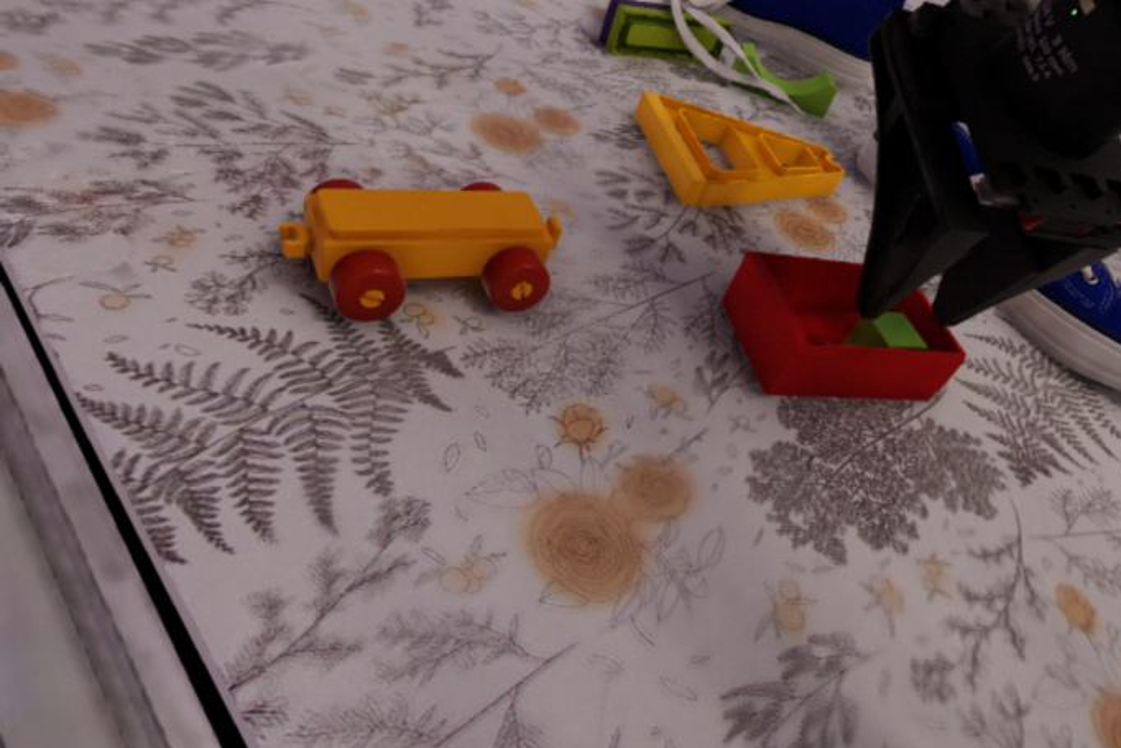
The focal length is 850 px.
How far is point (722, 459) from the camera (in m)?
0.348
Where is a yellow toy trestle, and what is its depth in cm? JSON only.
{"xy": [668, 142], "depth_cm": 49.6}
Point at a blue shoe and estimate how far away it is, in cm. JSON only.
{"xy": [1092, 329], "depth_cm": 48.0}
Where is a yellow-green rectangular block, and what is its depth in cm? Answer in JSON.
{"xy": [640, 36], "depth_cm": 59.2}
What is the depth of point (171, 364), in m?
0.292
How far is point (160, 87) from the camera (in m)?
0.398
